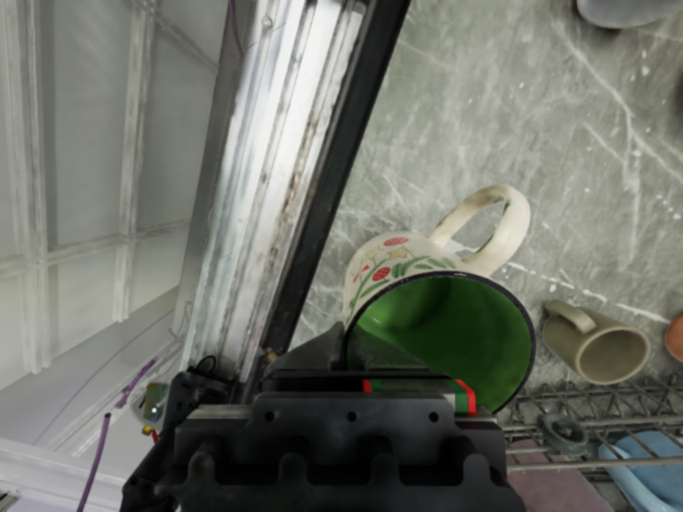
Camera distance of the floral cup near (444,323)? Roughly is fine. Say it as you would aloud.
Twenty-one centimetres
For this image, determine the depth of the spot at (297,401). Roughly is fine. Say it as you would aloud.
Six centimetres
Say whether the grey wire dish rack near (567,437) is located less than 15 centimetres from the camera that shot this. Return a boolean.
False
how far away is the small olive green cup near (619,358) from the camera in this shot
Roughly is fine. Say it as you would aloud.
Twenty-four centimetres
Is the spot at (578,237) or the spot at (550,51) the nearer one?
The spot at (550,51)
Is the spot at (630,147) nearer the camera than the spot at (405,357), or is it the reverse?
The spot at (405,357)
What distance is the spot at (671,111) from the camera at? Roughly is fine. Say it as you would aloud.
Twenty-one centimetres
